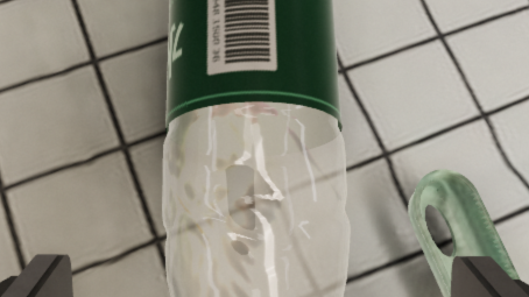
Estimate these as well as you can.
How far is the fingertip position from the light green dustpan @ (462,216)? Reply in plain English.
Around 107 mm, I'd say.
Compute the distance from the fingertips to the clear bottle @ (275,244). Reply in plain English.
That's about 29 mm.
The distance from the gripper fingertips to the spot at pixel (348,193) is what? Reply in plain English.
I estimate 107 mm.
